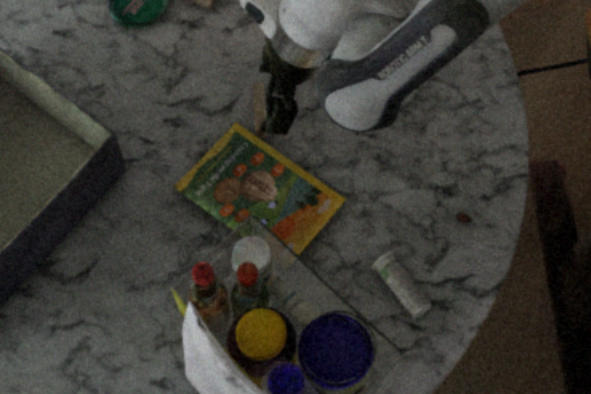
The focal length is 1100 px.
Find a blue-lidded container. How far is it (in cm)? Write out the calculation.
Location: (336, 359)
Endpoints: (297, 351), (373, 351)
Apparent span = 373 − 297 = 76 px
Physical span ≈ 8.6 cm
Depth = focal length × physical span ÷ apparent span = 1100 × 8.6 ÷ 76 = 124.5 cm
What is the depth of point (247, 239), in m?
1.341
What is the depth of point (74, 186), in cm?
137.2
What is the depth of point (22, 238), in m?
1.332
